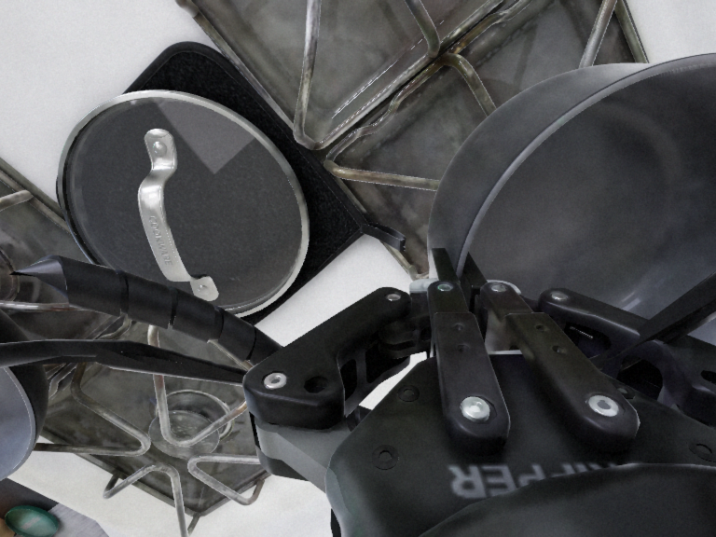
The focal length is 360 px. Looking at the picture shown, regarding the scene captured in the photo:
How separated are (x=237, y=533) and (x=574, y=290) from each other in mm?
489

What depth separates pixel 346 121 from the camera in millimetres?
250

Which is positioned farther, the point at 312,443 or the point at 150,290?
the point at 150,290

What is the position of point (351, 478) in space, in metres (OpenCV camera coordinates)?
(-0.001, 0.037, 0.065)

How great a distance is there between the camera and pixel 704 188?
0.625 feet

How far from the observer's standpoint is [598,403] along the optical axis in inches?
2.73

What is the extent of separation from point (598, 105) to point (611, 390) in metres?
0.178

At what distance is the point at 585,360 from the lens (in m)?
0.080

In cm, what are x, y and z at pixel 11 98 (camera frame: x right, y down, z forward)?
(-22.5, -11.2, 26.0)

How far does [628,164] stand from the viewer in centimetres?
19.9

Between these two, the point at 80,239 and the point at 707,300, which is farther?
the point at 80,239

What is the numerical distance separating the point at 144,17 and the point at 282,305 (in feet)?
0.709

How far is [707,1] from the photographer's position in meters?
0.208

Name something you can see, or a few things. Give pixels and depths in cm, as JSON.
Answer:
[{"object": "clear pot lid", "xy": [160, 219], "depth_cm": 23.0}, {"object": "grate", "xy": [79, 451], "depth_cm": 35.3}]

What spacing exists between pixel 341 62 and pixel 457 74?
0.267 ft

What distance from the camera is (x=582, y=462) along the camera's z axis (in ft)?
0.210

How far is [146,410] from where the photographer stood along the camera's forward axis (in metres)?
0.407

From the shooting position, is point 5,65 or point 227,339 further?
point 5,65
